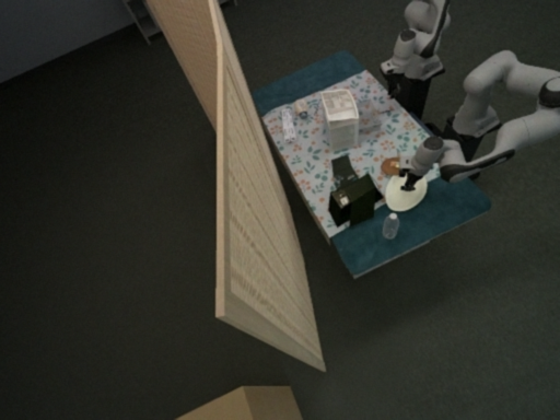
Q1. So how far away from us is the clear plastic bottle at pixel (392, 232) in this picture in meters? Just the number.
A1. 1.45

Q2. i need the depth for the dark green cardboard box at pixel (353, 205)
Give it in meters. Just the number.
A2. 1.56

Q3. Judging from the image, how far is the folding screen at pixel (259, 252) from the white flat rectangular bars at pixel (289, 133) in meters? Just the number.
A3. 1.23

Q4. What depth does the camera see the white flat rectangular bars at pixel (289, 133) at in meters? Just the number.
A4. 1.94

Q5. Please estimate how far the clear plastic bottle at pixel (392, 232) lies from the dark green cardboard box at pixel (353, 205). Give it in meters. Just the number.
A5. 0.22

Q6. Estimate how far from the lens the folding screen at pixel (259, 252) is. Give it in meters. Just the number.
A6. 0.85

